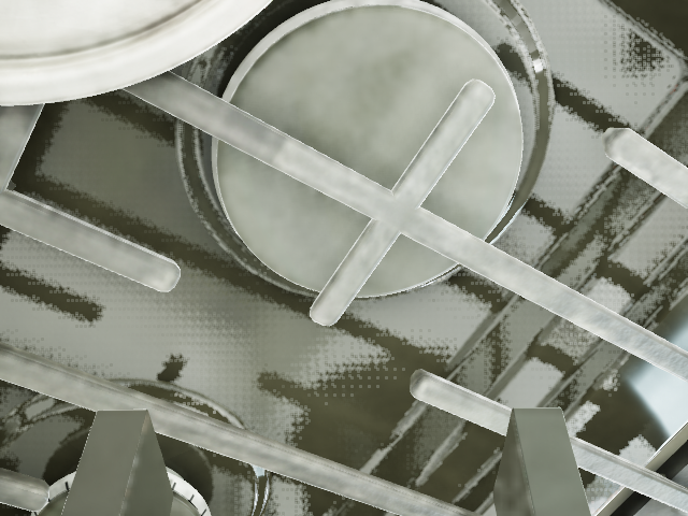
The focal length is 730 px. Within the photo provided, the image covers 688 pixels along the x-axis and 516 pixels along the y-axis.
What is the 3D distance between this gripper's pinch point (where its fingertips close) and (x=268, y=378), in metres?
0.213

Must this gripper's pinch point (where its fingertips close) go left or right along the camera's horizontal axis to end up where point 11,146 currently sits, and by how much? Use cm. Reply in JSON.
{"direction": "left", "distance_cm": 8.5}

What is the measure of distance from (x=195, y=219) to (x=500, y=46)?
0.127 meters

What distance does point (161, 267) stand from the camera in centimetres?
21.2

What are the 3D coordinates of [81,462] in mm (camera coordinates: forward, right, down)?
(91, -33, 26)

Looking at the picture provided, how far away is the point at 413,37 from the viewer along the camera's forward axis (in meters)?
0.223

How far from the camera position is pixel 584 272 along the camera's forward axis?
291 mm

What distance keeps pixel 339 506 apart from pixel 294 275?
0.504ft

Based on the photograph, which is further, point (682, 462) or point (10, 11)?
point (682, 462)

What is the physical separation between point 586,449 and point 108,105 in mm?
215

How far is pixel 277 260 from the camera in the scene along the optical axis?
0.255 meters

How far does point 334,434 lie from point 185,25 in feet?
0.709

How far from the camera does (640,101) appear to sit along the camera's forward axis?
0.274m

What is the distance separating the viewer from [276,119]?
0.754 ft

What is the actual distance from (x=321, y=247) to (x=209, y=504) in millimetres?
158

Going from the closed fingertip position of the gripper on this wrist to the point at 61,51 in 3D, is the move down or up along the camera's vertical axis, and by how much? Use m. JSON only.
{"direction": "up", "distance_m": 0.077}

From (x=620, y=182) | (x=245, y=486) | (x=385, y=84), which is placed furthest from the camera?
(x=245, y=486)

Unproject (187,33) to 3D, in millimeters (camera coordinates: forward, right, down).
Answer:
(173, -37, -53)

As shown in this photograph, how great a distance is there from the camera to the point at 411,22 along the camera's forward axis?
8.70 inches

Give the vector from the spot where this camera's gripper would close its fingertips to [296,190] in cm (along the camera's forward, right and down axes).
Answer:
(13.6, -1.4, -4.9)

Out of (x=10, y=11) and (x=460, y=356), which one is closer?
(x=10, y=11)

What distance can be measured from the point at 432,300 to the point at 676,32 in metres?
0.136

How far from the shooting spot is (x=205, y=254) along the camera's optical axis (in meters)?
0.281

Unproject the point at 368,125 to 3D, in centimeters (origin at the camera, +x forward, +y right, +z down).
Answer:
(23.4, 0.8, -4.3)

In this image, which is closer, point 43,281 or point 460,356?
point 43,281

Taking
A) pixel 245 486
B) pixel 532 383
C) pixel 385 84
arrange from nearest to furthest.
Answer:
pixel 385 84
pixel 532 383
pixel 245 486

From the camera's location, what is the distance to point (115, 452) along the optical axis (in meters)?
0.092
